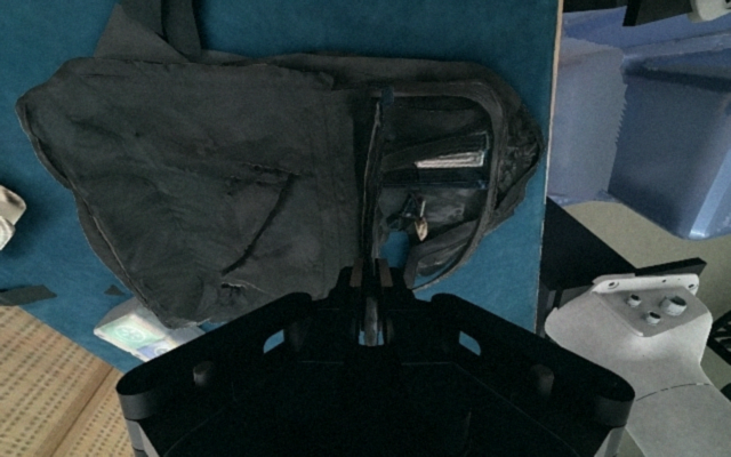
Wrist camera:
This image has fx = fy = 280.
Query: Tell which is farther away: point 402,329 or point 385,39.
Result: Point 385,39.
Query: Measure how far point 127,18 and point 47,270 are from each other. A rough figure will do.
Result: 0.34 meters.
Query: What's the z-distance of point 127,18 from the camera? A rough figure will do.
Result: 0.22 meters.
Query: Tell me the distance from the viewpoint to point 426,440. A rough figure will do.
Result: 0.05 meters.
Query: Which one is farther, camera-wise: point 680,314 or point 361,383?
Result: Point 680,314.
